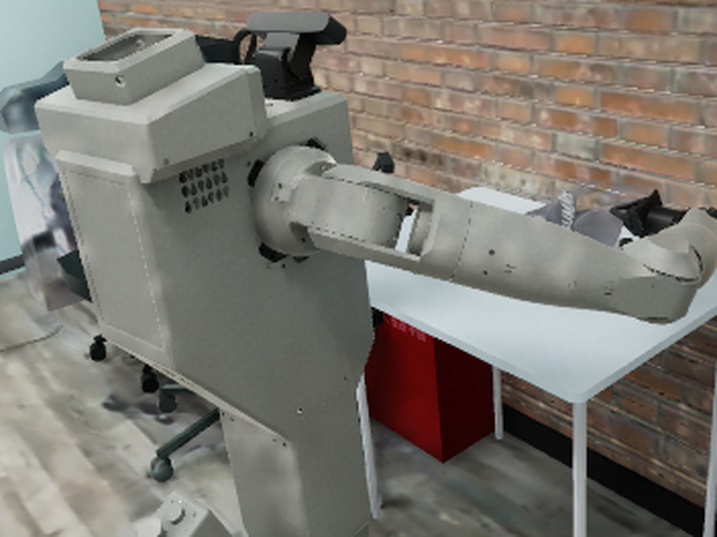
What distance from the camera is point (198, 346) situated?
1094mm

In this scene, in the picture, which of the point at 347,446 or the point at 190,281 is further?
the point at 347,446

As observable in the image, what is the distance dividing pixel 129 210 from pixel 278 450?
49.9 centimetres

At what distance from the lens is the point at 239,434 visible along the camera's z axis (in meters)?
1.38

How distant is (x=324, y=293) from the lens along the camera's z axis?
1261 millimetres

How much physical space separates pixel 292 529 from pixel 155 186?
0.68 m

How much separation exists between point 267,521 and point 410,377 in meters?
0.94

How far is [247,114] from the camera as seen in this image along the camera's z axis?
101.6cm

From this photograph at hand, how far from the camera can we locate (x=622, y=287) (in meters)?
1.07

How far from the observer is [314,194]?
3.509 ft

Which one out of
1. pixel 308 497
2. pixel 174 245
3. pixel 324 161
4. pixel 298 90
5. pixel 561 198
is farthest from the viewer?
pixel 561 198

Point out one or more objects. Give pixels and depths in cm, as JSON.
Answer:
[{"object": "black office chair", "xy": [161, 472], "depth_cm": 237.3}]

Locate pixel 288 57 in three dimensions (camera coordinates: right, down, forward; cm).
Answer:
(-10.3, -30.7, 118.7)

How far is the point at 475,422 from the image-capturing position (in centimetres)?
236.6

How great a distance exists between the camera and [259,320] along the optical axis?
3.834ft

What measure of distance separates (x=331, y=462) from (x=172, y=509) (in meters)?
0.26

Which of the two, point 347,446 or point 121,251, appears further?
point 347,446

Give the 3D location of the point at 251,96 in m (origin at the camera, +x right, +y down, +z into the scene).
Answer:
(-0.133, -0.214, 1.015)
